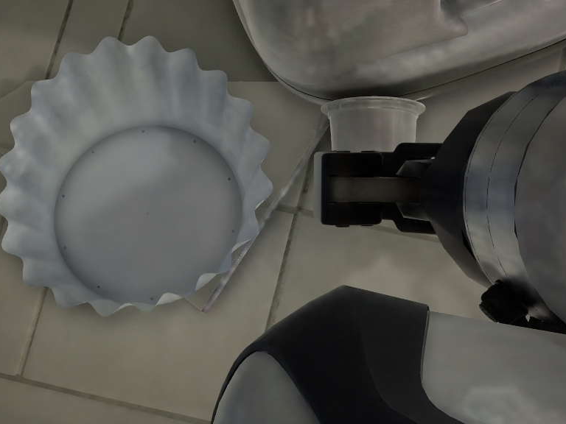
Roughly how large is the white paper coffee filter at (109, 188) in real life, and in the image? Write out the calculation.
True size ≈ 12.8 cm
Endpoints: (45, 286), (195, 58)
Size in pixels = √((195 − 45)² + (286 − 58)²) = 273 px
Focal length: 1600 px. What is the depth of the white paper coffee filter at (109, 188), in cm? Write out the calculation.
Distance = focal length × true size ÷ size in pixels = 1600 × 12.8 ÷ 273 = 75.0 cm
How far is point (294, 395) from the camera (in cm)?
38.6
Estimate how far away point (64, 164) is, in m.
0.79
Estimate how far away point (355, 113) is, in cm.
74.1
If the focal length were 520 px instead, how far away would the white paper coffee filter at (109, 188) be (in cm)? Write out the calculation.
Distance = focal length × true size ÷ size in pixels = 520 × 12.8 ÷ 273 = 24.4 cm
